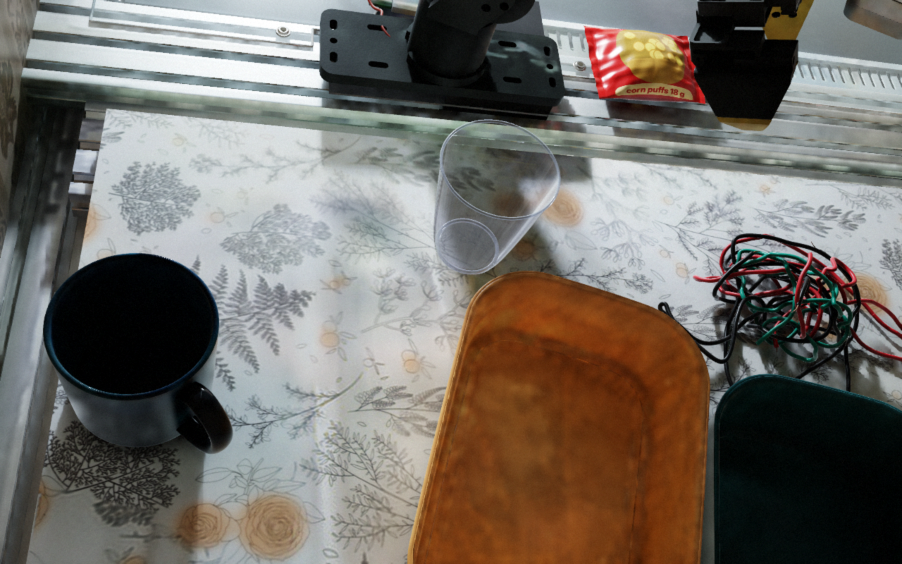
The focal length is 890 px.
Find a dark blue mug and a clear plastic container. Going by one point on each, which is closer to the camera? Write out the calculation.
Dark blue mug: at (106, 328), depth ~ 55.3 cm
Clear plastic container: at (489, 190), depth ~ 65.5 cm
Compare the depths: 55.3 < 65.5
Closer: dark blue mug
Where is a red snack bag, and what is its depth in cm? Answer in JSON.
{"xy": [620, 73], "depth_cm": 76.7}
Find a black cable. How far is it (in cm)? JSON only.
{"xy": [762, 302], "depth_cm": 65.7}
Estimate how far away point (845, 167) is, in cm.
83.3
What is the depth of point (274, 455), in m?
0.551
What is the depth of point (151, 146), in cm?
64.8
